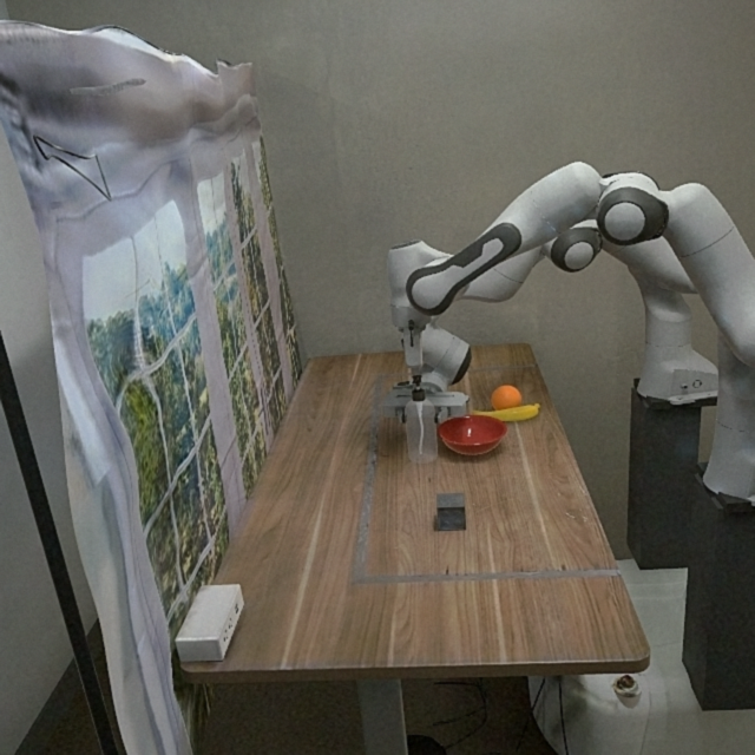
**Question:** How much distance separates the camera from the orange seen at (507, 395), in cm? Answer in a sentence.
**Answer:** From where the picture was taken, the orange seen at (507, 395) is about 195 centimeters away.

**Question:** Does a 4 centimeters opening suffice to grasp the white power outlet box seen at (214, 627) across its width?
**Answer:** nope

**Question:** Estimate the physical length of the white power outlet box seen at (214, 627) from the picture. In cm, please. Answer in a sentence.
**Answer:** Tip to tip, the white power outlet box seen at (214, 627) measures about 14 centimeters.

